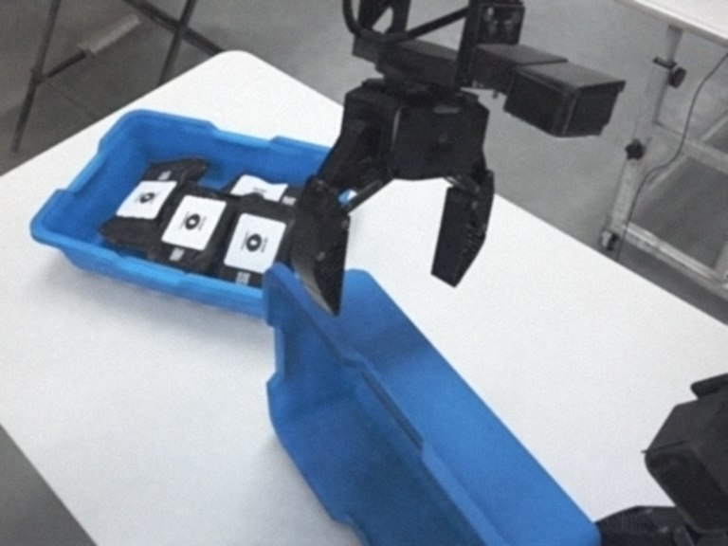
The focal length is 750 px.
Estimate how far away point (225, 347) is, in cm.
80.8
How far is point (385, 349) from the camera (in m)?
0.53
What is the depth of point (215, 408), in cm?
76.0
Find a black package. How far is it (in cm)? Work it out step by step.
Position in the image: (126, 227)
Endpoints: (116, 244), (185, 156)
Apparent size = sqrt((185 - 116)^2 + (244 - 156)^2) = 112 px
Physical size ≈ 14.3 cm
Distance = focal length * physical size / apparent size = 750 * 14.3 / 112 = 95.8 cm
